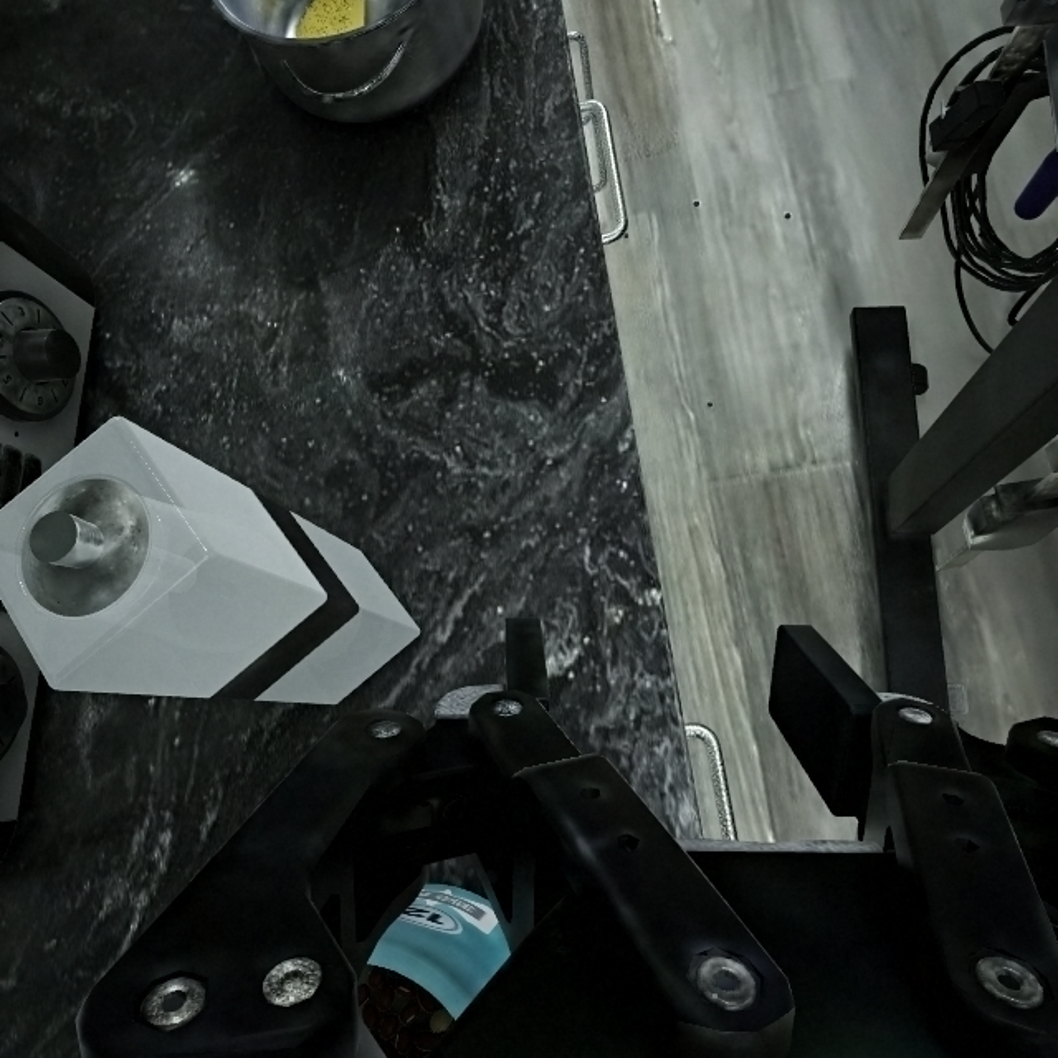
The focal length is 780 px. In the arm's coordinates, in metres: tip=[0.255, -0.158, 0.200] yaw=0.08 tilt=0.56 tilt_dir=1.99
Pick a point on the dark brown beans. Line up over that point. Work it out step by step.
Dark brown beans: at (372, 1012)
Going straight down, the gripper lands at: (658, 683)
Error right in the picture ≈ -0.099 m
Error up in the picture ≈ -0.112 m
Picture right, in the arm's axes = (cos(yaw), sin(yaw)) = (cos(0.08), sin(0.08)) = (0.997, 0.080)
Picture up, in the arm's axes = (-sin(yaw), cos(yaw)) = (-0.080, 0.997)
Move = error right × picture right + error up × picture up = -0.099 × (0.997, 0.080) + (-0.112) × (-0.080, 0.997) = (-0.090, -0.120) m
Target = tip + move = (0.255, -0.158) + (-0.090, -0.120) = (0.165, -0.278) m
Distance to move = √((-0.090)² + (-0.120)²) = 0.150 m
Lined up to begin with (within 0.02 m)? 0.150 ≥ 0.02, so no
